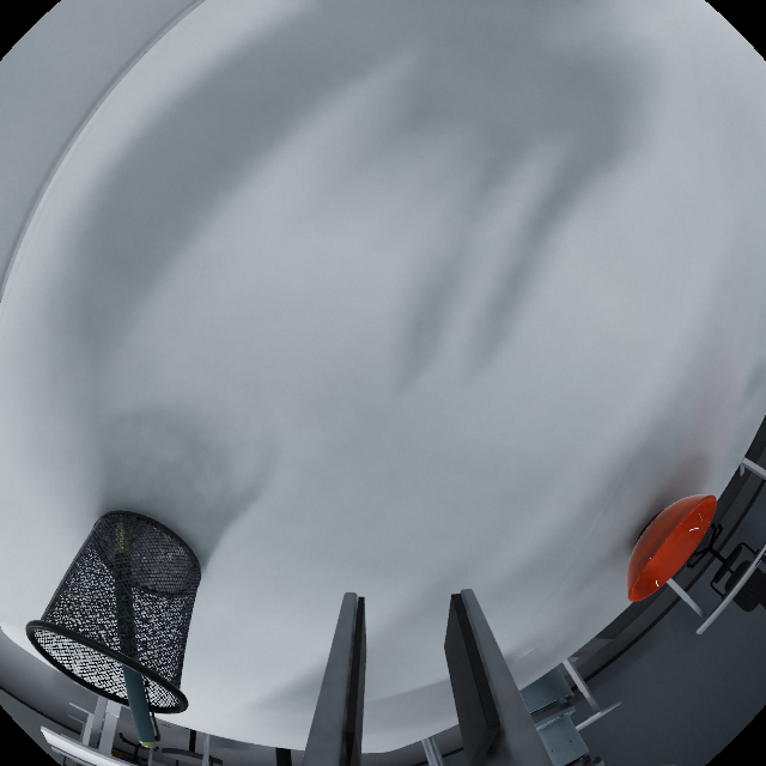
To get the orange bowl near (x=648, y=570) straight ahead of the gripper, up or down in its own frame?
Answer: down
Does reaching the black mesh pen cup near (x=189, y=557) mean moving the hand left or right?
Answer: left
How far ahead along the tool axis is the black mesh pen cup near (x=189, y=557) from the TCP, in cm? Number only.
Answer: 7.5
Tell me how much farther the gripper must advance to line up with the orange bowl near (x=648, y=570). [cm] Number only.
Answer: 18.5
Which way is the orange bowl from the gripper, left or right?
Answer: right
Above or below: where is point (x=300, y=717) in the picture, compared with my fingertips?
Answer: below
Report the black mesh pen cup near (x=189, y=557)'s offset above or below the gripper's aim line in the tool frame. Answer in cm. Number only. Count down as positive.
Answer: 3.5
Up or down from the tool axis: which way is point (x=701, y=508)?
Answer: down
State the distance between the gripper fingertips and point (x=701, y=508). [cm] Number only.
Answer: 41.6
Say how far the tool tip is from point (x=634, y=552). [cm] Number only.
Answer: 32.5
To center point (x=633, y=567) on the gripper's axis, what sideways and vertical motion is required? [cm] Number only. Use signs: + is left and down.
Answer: [-25.1, 12.3]
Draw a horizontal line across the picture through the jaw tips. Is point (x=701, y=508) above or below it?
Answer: above
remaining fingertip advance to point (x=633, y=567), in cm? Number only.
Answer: 14.6
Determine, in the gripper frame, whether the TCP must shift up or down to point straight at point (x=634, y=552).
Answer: down
